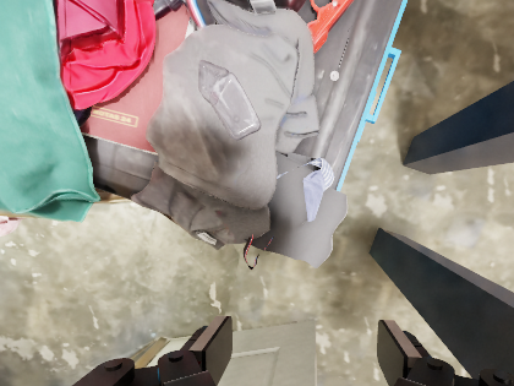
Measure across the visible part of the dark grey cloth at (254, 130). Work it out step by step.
True size ≈ 27.8 cm
Opposite edges: (230, 243), (282, 8)
Size in the image = √((282 − 230)² + (243 − 8)²) = 241 px
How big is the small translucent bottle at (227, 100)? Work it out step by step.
True size ≈ 8.4 cm
Opposite edges: (204, 60), (247, 135)
Size in the image = √((247 − 204)² + (135 − 60)²) = 86 px
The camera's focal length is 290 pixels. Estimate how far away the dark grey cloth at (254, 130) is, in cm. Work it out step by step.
Depth = focal length × true size ÷ size in the image = 290 × 27.8 ÷ 241 = 33.5 cm
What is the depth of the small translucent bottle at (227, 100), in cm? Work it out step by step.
Depth = focal length × true size ÷ size in the image = 290 × 8.4 ÷ 86 = 28.3 cm
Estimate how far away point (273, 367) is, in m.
1.199
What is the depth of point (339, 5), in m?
0.338
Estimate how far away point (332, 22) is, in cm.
34.2
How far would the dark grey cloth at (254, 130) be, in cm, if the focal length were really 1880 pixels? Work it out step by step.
Depth = focal length × true size ÷ size in the image = 1880 × 27.8 ÷ 241 = 216.9 cm
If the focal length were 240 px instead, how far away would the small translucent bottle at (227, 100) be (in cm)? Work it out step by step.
Depth = focal length × true size ÷ size in the image = 240 × 8.4 ÷ 86 = 23.4 cm
